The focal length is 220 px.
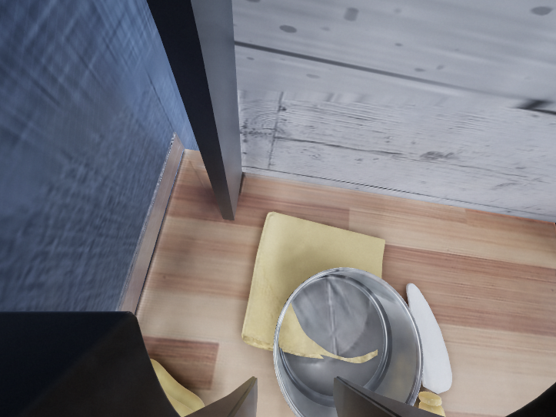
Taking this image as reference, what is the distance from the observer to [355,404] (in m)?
0.078

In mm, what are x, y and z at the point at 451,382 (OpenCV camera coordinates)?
(132, 135, 165)

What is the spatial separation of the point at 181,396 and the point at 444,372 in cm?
18.9

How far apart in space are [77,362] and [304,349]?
0.586 ft

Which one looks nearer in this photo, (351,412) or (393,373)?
(351,412)

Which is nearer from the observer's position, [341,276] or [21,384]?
[21,384]

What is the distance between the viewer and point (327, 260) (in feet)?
0.601

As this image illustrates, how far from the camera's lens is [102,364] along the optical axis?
0.055 ft

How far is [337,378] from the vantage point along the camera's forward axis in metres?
0.100

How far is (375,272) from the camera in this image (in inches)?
7.27

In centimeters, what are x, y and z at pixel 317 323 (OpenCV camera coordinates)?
(3.2, 9.3, 16.8)

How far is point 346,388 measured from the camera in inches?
3.40

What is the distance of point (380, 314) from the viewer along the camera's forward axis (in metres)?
0.175

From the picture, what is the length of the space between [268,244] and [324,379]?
0.347 ft

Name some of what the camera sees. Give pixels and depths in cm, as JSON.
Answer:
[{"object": "silver metal pan", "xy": [352, 313], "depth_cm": 17.3}]

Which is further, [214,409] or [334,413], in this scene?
[334,413]

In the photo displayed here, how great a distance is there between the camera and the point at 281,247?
7.10 inches

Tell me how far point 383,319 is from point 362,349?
2.8cm
